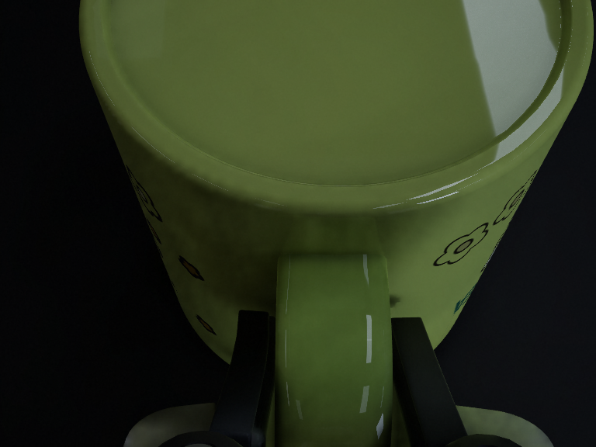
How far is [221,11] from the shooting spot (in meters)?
0.11

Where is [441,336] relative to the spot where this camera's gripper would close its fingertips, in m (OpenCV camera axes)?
(0.031, 0.002, 0.048)

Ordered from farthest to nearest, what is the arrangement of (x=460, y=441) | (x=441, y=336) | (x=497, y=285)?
(x=497, y=285) > (x=441, y=336) > (x=460, y=441)

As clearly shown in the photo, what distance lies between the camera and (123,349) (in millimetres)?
184

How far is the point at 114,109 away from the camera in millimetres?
99

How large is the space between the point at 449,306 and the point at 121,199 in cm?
10.7

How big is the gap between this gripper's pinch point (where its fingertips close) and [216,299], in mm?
27

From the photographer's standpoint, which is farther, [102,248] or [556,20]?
[102,248]

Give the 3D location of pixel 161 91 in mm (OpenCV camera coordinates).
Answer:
(-21, -20, 102)

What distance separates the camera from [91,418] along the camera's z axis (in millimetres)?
176

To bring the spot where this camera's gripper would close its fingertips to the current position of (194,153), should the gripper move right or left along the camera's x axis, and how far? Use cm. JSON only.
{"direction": "left", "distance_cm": 2.0}

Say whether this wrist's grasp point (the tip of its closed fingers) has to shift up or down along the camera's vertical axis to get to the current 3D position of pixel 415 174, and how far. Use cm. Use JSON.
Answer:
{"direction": "up", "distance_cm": 3.3}

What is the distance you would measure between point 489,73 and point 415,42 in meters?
0.01

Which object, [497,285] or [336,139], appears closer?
[336,139]

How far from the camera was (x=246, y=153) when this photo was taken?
9.7 centimetres

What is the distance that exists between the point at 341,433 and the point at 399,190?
0.04 metres

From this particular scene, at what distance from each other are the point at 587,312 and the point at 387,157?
12.1 cm

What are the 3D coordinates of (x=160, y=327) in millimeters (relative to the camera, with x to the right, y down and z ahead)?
(-38, 29, 186)

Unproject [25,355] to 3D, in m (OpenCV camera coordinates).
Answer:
(-0.073, 0.036, 0.183)

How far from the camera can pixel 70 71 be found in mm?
223

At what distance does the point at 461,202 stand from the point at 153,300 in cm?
11.7

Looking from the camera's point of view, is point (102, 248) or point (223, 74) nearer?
point (223, 74)

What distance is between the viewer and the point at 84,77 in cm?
22.2

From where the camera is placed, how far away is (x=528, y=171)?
104 millimetres

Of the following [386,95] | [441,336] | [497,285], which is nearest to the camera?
[386,95]

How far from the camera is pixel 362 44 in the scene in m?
0.11
